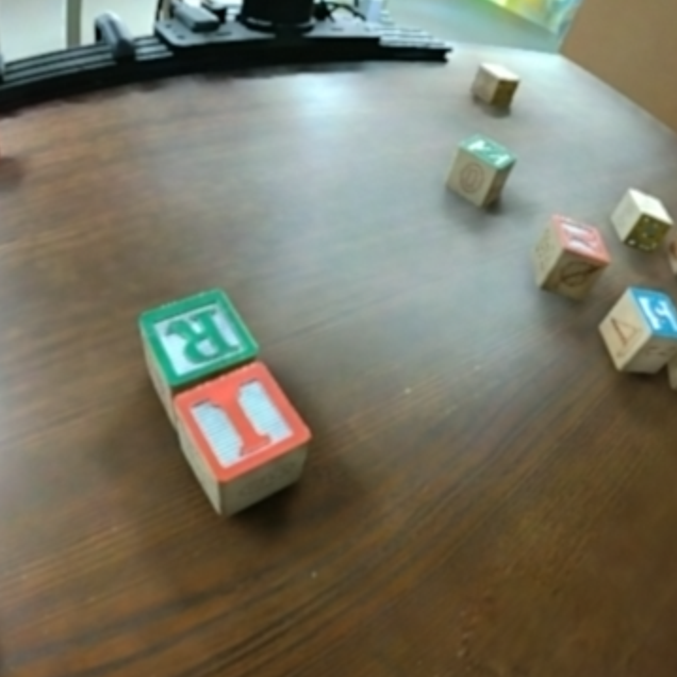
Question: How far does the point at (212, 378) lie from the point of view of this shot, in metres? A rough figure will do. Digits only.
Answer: 0.15

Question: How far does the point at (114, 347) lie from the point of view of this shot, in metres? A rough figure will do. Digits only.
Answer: 0.18

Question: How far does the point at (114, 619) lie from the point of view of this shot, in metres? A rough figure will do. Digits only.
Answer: 0.12

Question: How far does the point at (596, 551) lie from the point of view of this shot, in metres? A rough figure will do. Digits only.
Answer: 0.16

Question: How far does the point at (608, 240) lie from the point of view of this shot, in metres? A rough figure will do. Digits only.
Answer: 0.30

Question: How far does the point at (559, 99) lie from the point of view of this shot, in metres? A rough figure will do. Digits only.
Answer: 0.49

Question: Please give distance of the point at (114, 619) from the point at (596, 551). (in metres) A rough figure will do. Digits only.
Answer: 0.17

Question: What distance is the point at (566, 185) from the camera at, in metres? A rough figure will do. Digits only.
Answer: 0.34

